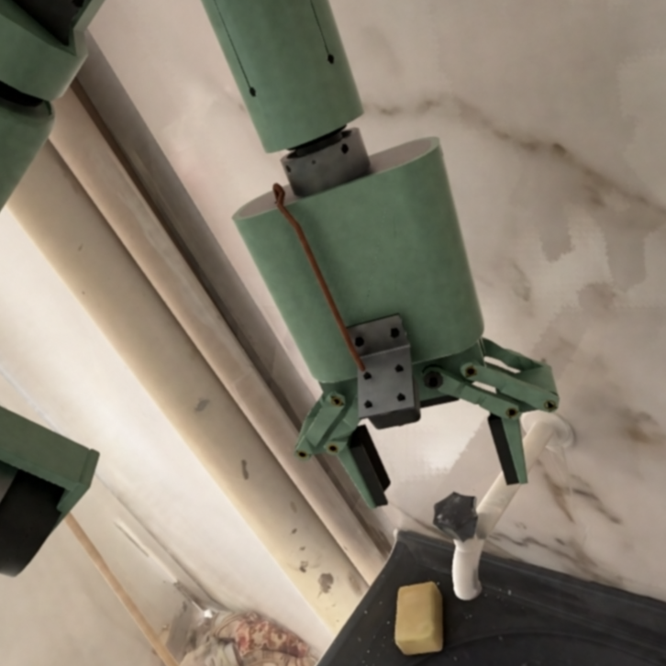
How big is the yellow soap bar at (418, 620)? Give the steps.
Physical size ≈ 7.4 cm
Edges: (417, 584), (419, 652)
Size in pixels = √((419 - 417)² + (652 - 584)²) = 68 px
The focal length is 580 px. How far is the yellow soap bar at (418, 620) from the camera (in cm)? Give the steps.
Distance from the camera = focal length × physical size / size in pixels = 580 × 7.4 / 68 = 63.1 cm
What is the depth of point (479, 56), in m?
0.305
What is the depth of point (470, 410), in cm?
50.8
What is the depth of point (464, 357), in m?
0.295
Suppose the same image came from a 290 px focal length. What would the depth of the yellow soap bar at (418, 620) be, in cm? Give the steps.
Distance from the camera = focal length × physical size / size in pixels = 290 × 7.4 / 68 = 31.6 cm
